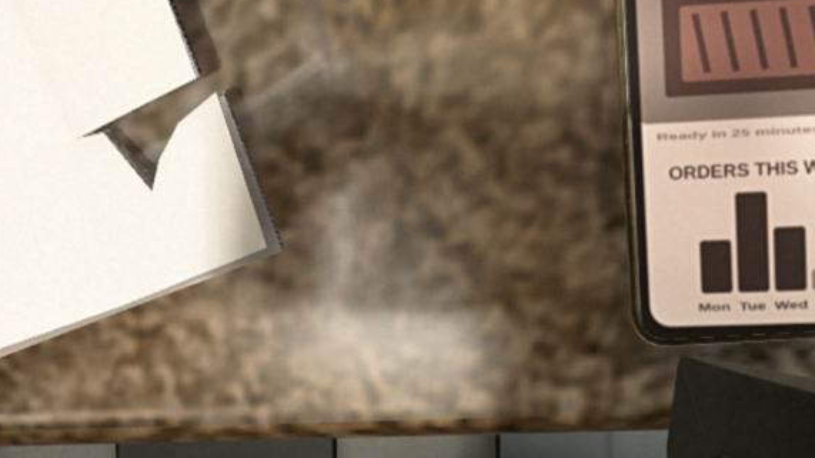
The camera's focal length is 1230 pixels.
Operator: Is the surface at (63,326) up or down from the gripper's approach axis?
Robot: It's down in the gripper's frame.
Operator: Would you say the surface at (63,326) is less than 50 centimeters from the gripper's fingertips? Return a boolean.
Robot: True
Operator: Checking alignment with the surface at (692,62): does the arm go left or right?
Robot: Right, judging by the image.
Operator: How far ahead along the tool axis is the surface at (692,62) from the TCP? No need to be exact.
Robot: 22 centimeters forward.
